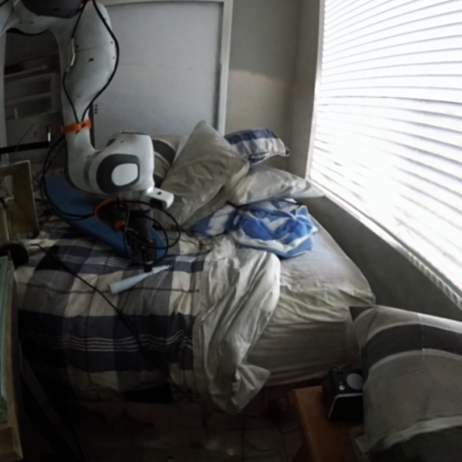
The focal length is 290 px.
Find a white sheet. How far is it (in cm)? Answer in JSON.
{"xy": [228, 340], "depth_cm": 69.2}
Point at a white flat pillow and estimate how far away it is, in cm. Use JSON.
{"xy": [263, 184], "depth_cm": 117.3}
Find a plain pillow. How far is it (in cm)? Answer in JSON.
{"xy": [208, 183], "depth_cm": 102.2}
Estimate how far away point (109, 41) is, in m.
0.401
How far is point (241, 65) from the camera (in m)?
1.763
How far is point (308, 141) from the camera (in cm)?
167.0
